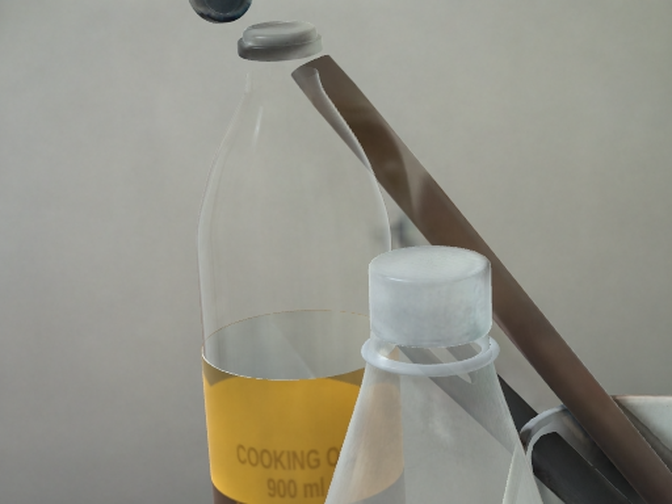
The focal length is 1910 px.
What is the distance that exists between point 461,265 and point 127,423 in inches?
21.27

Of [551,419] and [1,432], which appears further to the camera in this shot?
[1,432]

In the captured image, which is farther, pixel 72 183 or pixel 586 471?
pixel 72 183

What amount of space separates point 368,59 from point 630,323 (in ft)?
0.610

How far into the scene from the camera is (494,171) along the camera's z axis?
3.007 feet

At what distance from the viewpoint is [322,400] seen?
2.135ft

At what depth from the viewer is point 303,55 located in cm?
63.8

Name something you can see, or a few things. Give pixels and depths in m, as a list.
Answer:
- black utensil (562, 475): 0.646 m

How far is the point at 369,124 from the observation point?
0.681m

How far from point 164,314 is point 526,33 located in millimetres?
221

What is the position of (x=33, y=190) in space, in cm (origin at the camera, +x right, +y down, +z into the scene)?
(-14.4, -2.9, 91.2)

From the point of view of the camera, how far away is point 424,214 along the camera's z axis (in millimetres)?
670

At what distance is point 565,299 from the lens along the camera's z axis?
0.937 meters

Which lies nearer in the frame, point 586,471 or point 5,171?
point 586,471

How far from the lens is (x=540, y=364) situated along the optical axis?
2.158ft

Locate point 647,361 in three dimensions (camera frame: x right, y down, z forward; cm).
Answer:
(15.4, 5.4, 94.9)

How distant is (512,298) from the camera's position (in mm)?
666

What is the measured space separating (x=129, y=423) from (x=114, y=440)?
0.012 metres
